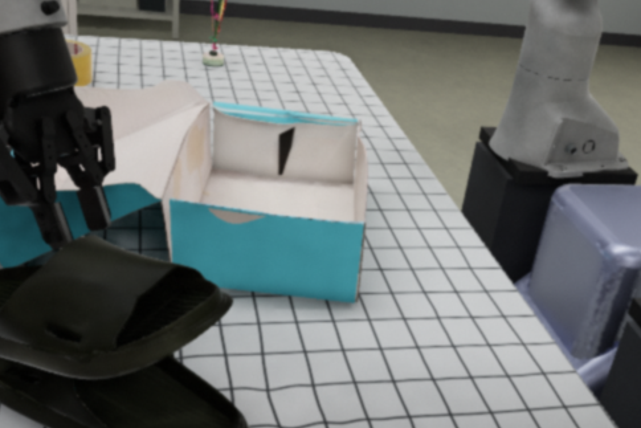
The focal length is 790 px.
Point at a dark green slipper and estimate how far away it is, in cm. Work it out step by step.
Position in the image: (73, 308)
Endpoints: (76, 377), (111, 243)
Apparent span = sqrt((111 - 76)**2 + (377 - 243)**2) = 138 px
Physical span ~ 11.1 cm
Depth = focal length * physical span / apparent span = 790 * 11.1 / 138 = 63.5 cm
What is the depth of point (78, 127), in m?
0.662
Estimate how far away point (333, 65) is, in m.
1.555
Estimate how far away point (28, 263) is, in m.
0.815
